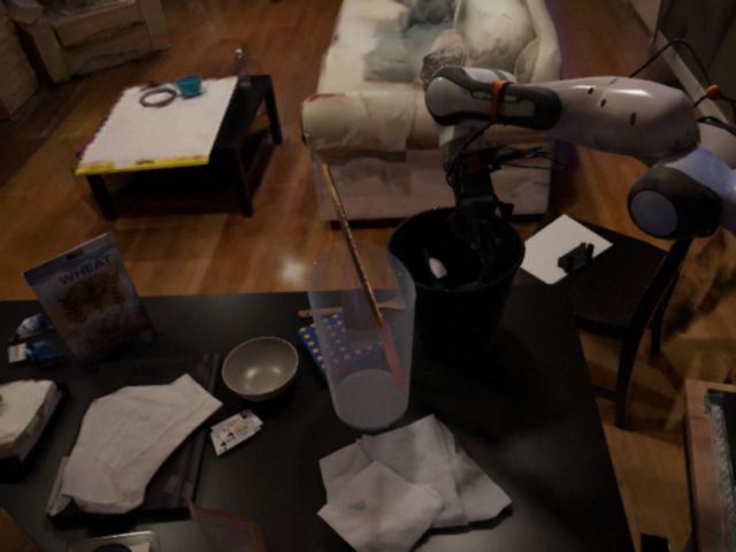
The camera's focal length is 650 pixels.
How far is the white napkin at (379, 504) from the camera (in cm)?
114.3
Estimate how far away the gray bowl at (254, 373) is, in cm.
143.2
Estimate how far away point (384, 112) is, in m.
2.68
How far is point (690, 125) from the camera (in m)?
0.89
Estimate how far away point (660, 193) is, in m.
0.85
